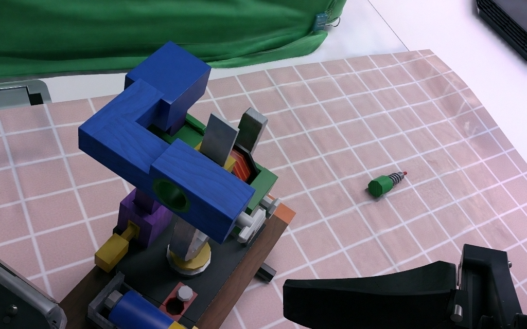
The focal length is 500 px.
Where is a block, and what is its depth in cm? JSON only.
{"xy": [115, 248], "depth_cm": 35.7}
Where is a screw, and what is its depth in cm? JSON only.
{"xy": [388, 181], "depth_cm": 58.8}
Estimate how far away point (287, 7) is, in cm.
66.1
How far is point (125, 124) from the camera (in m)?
0.23
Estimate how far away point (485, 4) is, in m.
0.92
